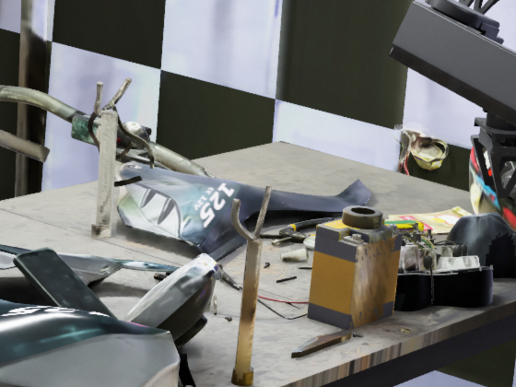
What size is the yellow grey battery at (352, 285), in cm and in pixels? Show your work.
True span ≈ 14.0 cm
Edges: (348, 330), (359, 228)
Span in pixels = √((359 - 348)² + (330 - 228)²) = 103 px
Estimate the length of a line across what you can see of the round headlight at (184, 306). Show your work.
True span ≈ 7.9 cm
Edges: (160, 282), (204, 326)
Span in pixels = √((204 - 160)² + (326 - 282)²) = 62 px
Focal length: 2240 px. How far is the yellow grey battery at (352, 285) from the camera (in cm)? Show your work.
Distance = focal length × true span / span in pixels = 2240 × 14.0 / 103 = 304.5 cm
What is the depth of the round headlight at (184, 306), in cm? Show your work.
Distance = focal length × true span / span in pixels = 2240 × 7.9 / 62 = 285.4 cm
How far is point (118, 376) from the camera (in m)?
2.602
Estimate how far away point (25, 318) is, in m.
2.621
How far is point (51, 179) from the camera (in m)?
4.859
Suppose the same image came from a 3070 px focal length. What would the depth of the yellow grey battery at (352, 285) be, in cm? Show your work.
Distance = focal length × true span / span in pixels = 3070 × 14.0 / 103 = 417.3 cm
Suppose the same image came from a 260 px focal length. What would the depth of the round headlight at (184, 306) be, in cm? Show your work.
Distance = focal length × true span / span in pixels = 260 × 7.9 / 62 = 33.1 cm
